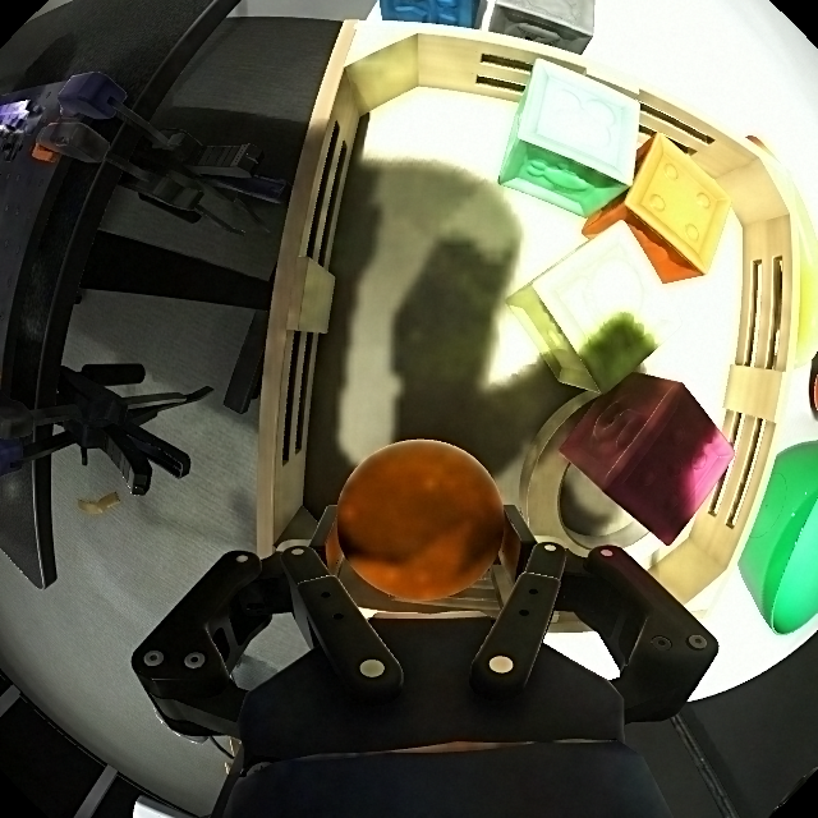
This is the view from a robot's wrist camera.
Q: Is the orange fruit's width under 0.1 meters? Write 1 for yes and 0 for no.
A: 1
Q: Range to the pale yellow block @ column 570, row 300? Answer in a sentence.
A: The pale yellow block @ column 570, row 300 has a depth from the camera of 0.133 meters.
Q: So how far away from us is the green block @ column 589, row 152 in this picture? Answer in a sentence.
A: The estimated depth of the green block @ column 589, row 152 from the camera is 0.122 meters.
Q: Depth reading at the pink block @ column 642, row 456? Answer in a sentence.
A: As far as I can tell, the pink block @ column 642, row 456 is 0.124 meters from the camera.
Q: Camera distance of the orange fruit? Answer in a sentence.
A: From where the picture was taken, the orange fruit is about 0.122 meters away.
